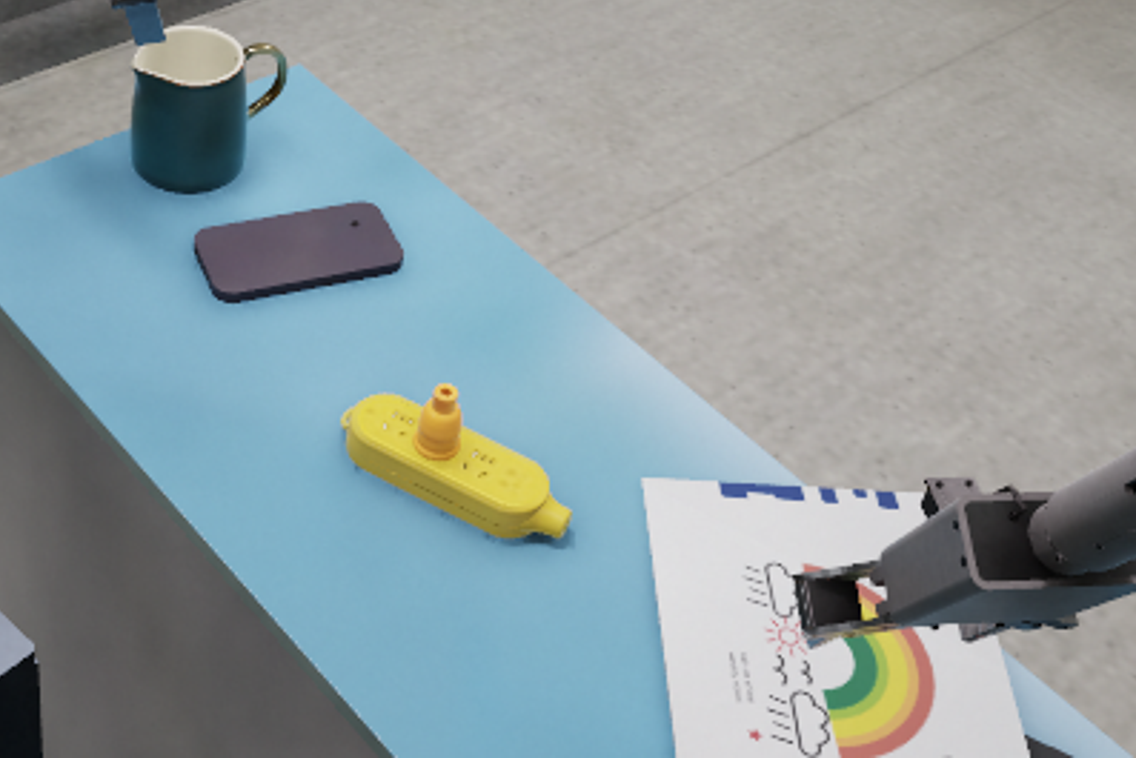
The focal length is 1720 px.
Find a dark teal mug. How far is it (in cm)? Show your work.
Pixel: (201, 70)
Edge pixels: (176, 194), (219, 31)
Size in the image = √((219 − 176)² + (194 − 31)²) = 169 px
Actual size ≈ 14.3 cm
Distance = focal length × actual size / size in the image = 1720 × 14.3 / 169 = 145.5 cm
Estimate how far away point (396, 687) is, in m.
1.12
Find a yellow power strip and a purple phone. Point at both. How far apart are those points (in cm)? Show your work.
Yellow power strip: pixel (376, 433), depth ≈ 124.8 cm
Purple phone: pixel (361, 227), depth ≈ 144.6 cm
Gap in the image plane ≈ 15.1 cm
Depth gap = 144.6 − 124.8 = 19.8 cm
Total distance = √(gap in the image plane² + depth gap²) = √(15.1² + 19.8²) = 24.9 cm
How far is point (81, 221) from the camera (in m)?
1.44
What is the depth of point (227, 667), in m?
1.26
